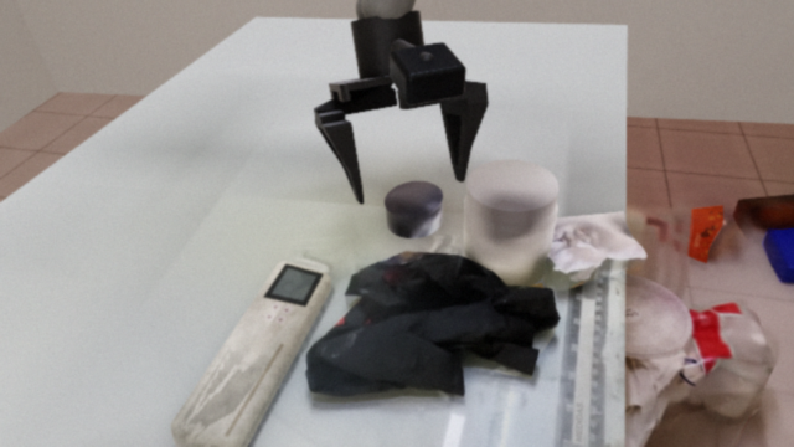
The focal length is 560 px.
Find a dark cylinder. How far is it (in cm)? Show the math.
Location: (403, 201)
Edges: (384, 209), (442, 209)
Size in pixels = 442 − 384 = 58 px
Real size ≈ 5.2 cm
Distance = focal length × real size / size in pixels = 560 × 5.2 / 58 = 50.2 cm
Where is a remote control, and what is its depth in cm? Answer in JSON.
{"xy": [285, 296], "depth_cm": 43.4}
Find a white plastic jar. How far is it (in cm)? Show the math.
Location: (522, 258)
Edges: (464, 238), (550, 246)
Size in pixels = √((550 − 464)² + (246 − 238)²) = 86 px
Real size ≈ 6.6 cm
Distance = focal length × real size / size in pixels = 560 × 6.6 / 86 = 43.0 cm
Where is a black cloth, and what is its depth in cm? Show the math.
Location: (411, 302)
Edges: (328, 329), (559, 319)
Size in pixels = √((559 − 328)² + (329 − 319)²) = 231 px
Real size ≈ 16.5 cm
Distance = focal length × real size / size in pixels = 560 × 16.5 / 231 = 40.0 cm
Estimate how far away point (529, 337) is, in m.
0.388
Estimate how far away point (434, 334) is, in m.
0.380
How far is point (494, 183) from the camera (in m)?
0.424
